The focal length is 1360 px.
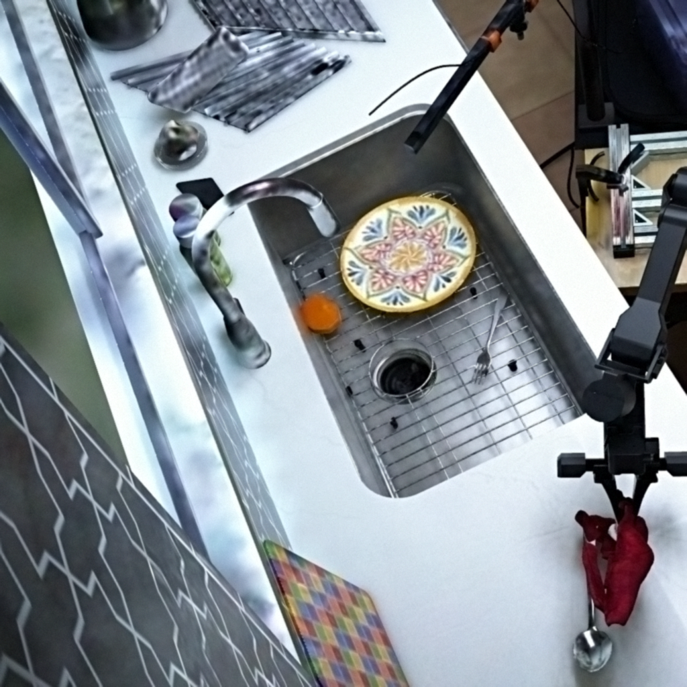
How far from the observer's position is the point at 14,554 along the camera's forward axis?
0.742 meters

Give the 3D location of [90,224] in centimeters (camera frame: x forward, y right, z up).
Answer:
(205.1, -38.0, 17.9)

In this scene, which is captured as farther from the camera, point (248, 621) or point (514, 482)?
point (514, 482)

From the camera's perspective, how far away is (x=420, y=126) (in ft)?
6.855

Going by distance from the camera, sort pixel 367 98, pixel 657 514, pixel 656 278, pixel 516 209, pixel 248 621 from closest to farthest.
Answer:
pixel 248 621, pixel 656 278, pixel 657 514, pixel 516 209, pixel 367 98

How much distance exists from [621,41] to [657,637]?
4.272ft

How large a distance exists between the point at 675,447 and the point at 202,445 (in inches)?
28.25

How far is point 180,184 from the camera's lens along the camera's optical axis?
2547 millimetres

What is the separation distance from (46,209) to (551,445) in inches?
34.18

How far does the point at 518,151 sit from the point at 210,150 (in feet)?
1.929

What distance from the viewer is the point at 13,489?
0.798 m

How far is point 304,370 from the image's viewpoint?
227.7 centimetres

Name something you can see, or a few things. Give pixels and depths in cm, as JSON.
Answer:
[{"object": "painted plate", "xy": [413, 261], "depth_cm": 259.2}, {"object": "multicolour checkered board", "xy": [338, 617], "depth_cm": 186.8}, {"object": "grey striped mat", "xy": [235, 66], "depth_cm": 264.0}, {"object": "silver serving spoon", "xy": [590, 651], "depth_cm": 191.4}, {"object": "sink rack", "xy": [511, 366], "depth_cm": 244.2}, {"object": "orange block", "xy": [325, 316], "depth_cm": 256.3}]

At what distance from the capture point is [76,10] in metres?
2.872

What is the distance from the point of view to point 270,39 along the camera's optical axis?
267.1 cm

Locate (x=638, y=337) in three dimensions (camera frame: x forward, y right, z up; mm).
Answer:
(1852, 401, 8)

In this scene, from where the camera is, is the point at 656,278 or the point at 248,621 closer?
the point at 248,621

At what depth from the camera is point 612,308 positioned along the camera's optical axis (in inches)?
86.41
